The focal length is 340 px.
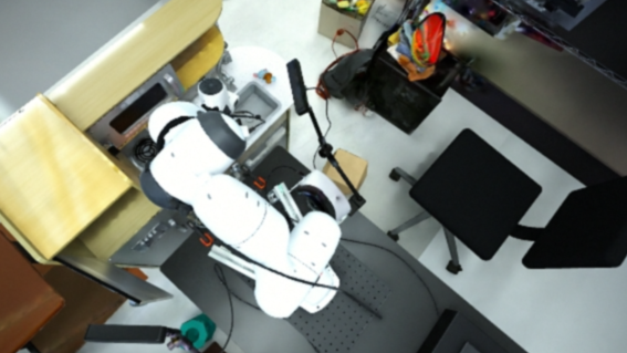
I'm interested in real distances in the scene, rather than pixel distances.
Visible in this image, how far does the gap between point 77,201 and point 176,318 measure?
1.08m

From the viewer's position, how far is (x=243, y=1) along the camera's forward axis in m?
2.27

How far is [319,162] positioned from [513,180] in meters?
0.98

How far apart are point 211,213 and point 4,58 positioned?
2.40m

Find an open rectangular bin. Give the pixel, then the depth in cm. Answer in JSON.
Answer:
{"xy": [325, 28], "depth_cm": 214.7}

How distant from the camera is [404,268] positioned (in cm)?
117.2

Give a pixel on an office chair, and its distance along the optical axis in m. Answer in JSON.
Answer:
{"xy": [468, 195], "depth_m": 1.504}

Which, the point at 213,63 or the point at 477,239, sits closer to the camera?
the point at 213,63

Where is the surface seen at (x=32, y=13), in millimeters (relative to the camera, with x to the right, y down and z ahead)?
(-1815, -1050, 2121)

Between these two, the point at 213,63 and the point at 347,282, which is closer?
the point at 347,282

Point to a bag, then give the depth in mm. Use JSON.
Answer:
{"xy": [347, 64], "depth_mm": 1900}

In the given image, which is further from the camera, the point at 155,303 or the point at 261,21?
the point at 261,21

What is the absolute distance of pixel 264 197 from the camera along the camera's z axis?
3.887 ft

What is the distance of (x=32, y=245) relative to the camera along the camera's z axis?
0.81 meters

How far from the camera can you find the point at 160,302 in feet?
5.64

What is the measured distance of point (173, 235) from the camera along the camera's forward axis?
1.39 metres

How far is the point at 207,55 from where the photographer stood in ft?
3.99

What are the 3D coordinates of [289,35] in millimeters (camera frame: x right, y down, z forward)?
(-163, -927, 2223)

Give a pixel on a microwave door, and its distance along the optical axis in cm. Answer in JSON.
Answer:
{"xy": [119, 124], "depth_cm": 103.9}

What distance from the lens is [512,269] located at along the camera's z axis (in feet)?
6.28

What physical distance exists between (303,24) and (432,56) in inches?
40.56
